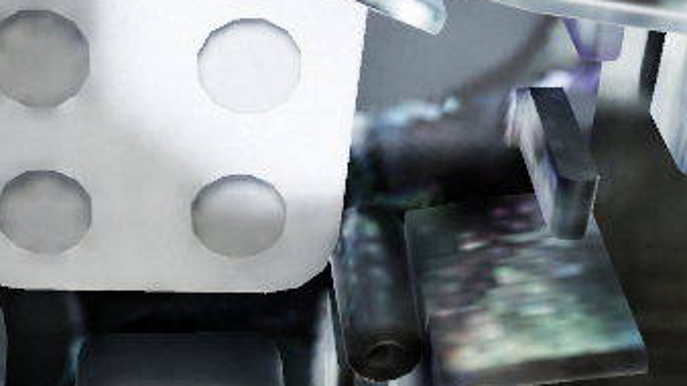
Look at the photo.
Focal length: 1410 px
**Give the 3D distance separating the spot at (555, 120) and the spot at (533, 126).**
0.2 cm or so.

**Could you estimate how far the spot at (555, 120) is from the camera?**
The depth is 8.1 cm.

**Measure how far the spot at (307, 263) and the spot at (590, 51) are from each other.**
I get 2.2 cm.

